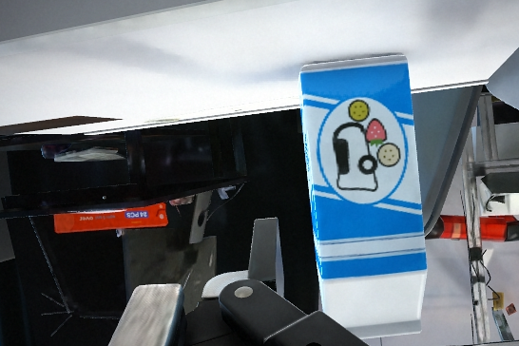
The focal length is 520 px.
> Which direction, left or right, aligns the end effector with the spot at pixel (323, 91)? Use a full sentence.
With respect to the fingers, the spot at pixel (323, 91) is located on the left.
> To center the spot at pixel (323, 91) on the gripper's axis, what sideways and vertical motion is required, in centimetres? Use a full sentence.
It's 2.2 cm left and 3.6 cm up in the gripper's frame.
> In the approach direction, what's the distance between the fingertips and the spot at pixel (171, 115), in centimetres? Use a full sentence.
The remaining forward travel before the fingers are even with the spot at pixel (171, 115) is 16.6 cm.
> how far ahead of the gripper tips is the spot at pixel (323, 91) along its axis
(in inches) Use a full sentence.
Counting only the direction the gripper points, the spot at pixel (323, 91) is ahead of the jaw tips by 1.0 in.
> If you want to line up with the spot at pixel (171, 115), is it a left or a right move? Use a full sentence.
Measured against the claw, the spot at pixel (171, 115) lies left.
